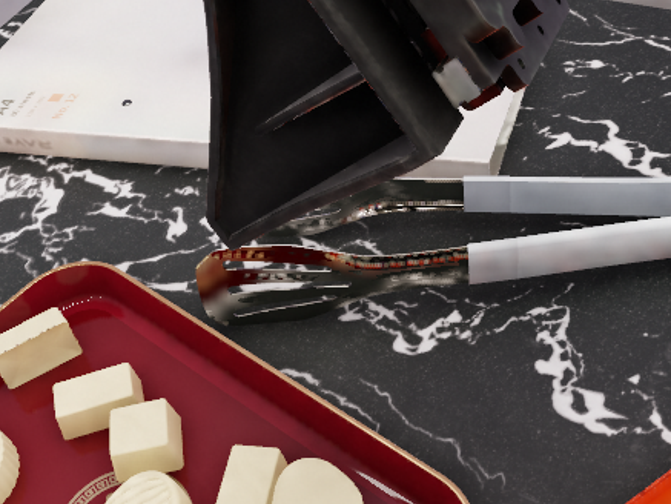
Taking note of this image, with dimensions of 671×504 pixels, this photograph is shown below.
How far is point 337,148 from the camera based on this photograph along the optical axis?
0.850 ft

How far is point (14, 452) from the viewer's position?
422 millimetres

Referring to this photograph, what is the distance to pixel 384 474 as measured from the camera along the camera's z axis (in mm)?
390

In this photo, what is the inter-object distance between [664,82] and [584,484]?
22.8cm

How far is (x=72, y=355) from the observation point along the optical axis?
45.8 cm

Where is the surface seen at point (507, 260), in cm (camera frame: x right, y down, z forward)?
(6.8, 0.4, 43.4)

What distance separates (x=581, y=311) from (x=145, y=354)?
182 mm

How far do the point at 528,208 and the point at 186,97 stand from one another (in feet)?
0.630

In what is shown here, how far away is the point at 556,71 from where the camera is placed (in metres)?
0.547

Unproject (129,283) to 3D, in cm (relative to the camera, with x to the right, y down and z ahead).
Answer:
(-9.0, 1.4, 46.1)

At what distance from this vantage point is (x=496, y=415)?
0.408 m

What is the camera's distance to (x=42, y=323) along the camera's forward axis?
449 mm

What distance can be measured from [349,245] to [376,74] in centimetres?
26.4

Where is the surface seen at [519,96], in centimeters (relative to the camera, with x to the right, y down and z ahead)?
(8.9, -7.5, 53.6)

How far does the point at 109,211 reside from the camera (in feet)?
1.737

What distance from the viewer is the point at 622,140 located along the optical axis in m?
0.504
